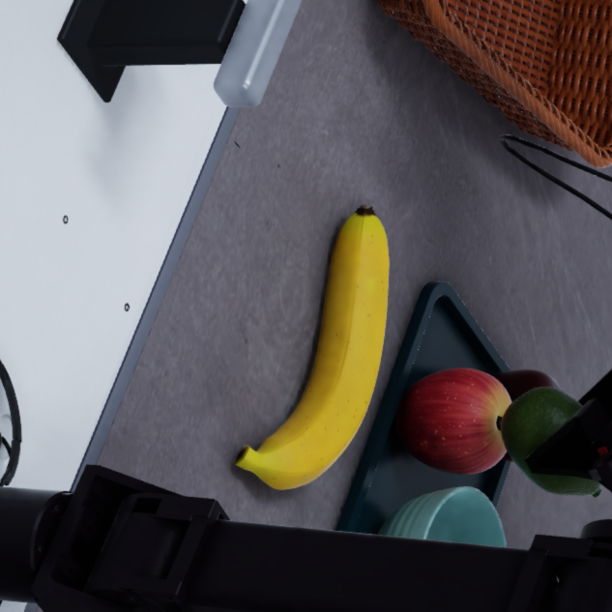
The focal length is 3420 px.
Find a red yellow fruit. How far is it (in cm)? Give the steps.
Position in the image: (455, 418)
Opposite edges: (447, 472), (457, 368)
Span in pixels = √((457 - 447)² + (472 - 368)²) = 104 px
Real span ≈ 6.8 cm
Depth = focal length × real span / span in pixels = 3420 × 6.8 / 104 = 223.6 cm
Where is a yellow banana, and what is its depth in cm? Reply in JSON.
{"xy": [341, 334], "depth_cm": 214.1}
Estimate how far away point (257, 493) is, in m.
2.108
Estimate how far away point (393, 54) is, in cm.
223.8
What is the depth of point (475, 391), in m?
2.203
